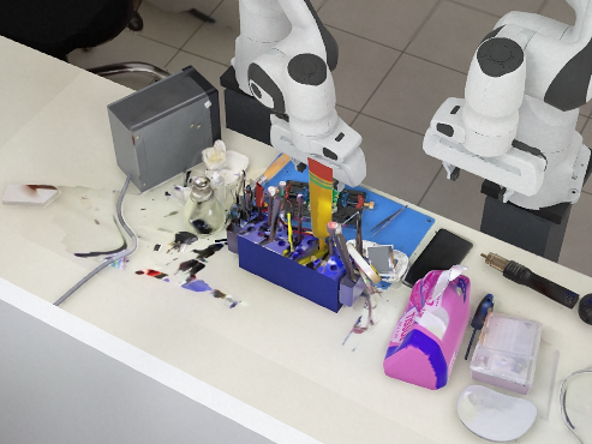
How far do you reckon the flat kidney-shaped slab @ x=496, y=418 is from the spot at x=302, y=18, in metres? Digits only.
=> 0.78
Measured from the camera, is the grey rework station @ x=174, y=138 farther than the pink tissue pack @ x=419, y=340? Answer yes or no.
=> yes
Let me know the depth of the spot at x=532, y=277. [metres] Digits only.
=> 2.21
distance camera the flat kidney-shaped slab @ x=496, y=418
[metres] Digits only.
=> 2.01
